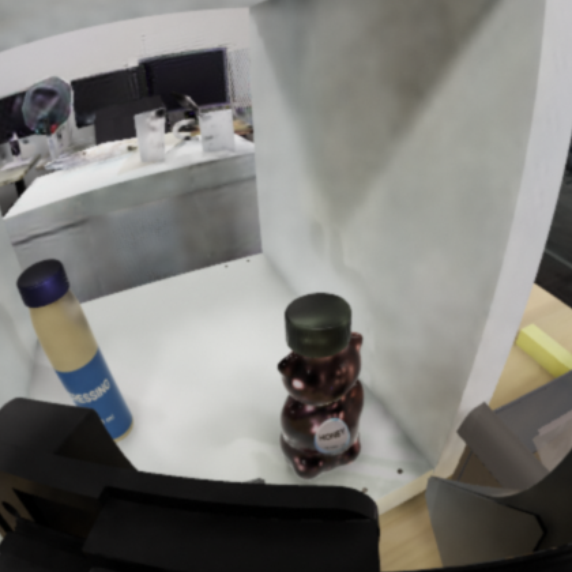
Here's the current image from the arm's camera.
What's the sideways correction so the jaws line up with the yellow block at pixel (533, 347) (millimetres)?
Right 231mm
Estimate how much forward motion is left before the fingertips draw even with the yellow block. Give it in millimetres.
279mm
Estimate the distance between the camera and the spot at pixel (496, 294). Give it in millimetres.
192mm
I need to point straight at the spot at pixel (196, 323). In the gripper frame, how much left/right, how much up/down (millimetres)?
Left 167mm / down 65mm
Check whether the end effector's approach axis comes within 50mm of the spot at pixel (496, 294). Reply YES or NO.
NO
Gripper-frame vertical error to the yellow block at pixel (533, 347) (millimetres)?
Down 98mm
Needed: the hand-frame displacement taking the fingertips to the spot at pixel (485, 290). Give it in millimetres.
Right 72mm / up 55mm / forward 77mm
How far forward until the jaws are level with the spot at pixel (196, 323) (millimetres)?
281mm
